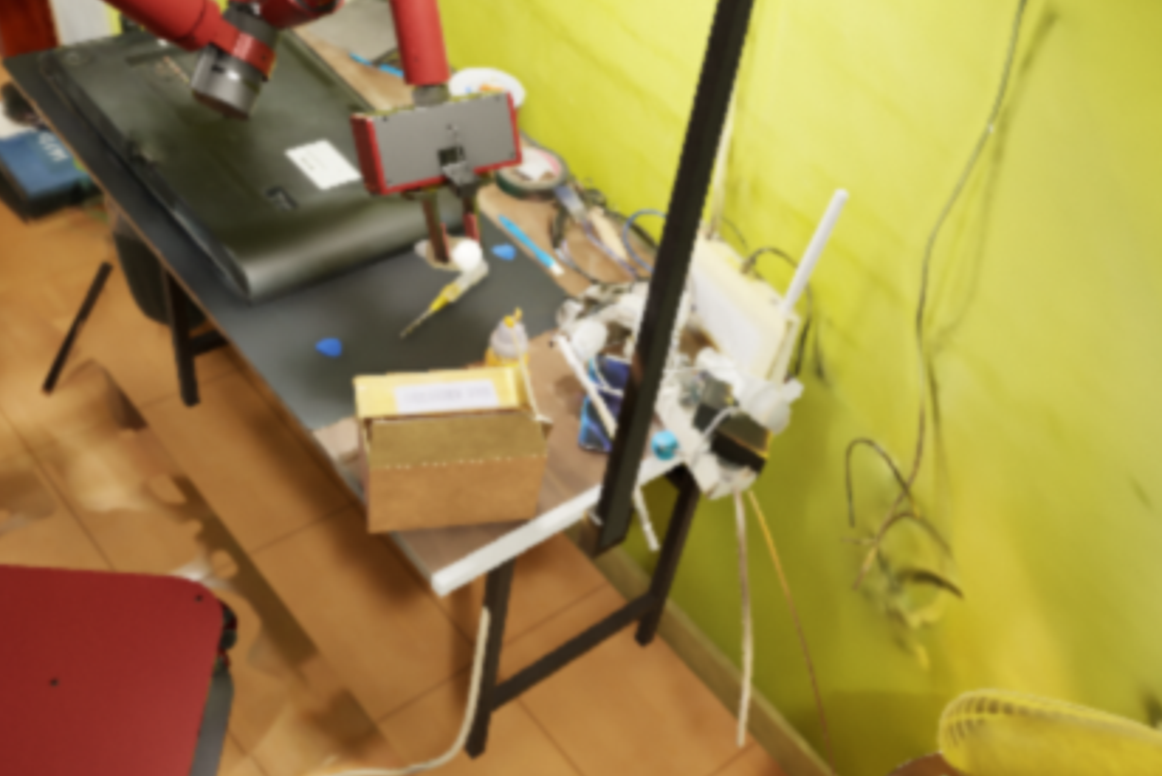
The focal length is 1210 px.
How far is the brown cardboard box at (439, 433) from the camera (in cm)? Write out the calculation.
Physical span ≈ 20.2 cm
Edges: (358, 442), (552, 421)
Apparent span = √((552 − 358)² + (442 − 421)²) = 195 px
Depth = focal length × physical span ÷ apparent span = 1210 × 20.2 ÷ 195 = 125.3 cm
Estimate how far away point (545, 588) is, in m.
2.154
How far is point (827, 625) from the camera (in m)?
1.792
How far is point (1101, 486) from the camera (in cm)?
131.6
